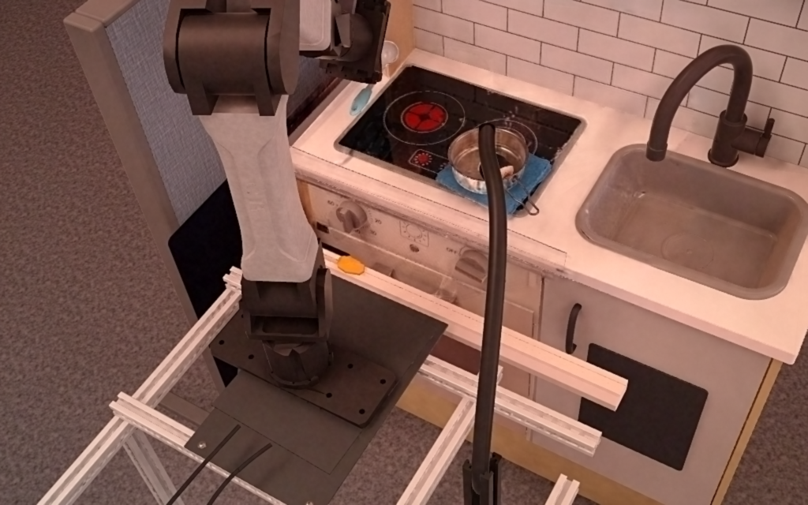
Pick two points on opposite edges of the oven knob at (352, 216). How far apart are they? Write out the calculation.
Physical size ≈ 4.2 cm
Endpoints: (343, 199), (358, 228)
Apparent size = sqrt((358 - 343)^2 + (228 - 199)^2) = 33 px
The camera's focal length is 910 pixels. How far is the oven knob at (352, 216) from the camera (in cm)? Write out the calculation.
Distance from the camera = focal length * physical size / apparent size = 910 * 4.2 / 33 = 115.8 cm
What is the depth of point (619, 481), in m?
1.33
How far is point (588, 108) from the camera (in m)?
1.21
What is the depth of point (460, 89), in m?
1.25
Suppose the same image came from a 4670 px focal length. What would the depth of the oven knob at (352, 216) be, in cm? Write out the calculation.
Distance from the camera = focal length * physical size / apparent size = 4670 * 4.2 / 33 = 594.4 cm
